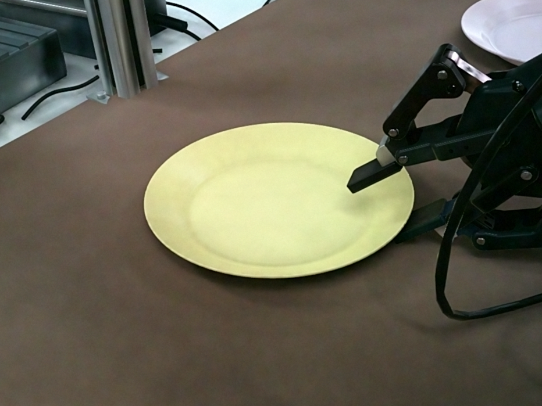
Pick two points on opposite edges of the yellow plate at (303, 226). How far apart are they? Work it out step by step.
True size: about 18.4 cm
Edges: (144, 200), (413, 200)
Size in pixels = 413 - 144 = 269 px
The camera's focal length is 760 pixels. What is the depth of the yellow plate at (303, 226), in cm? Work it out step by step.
Depth = focal length * true size / size in pixels = 760 * 18.4 / 269 = 52.0 cm
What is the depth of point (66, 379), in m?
0.434
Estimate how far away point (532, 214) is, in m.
0.459
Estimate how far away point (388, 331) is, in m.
0.435
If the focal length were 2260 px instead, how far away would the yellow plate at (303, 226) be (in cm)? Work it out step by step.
Depth = focal length * true size / size in pixels = 2260 * 18.4 / 269 = 154.6 cm
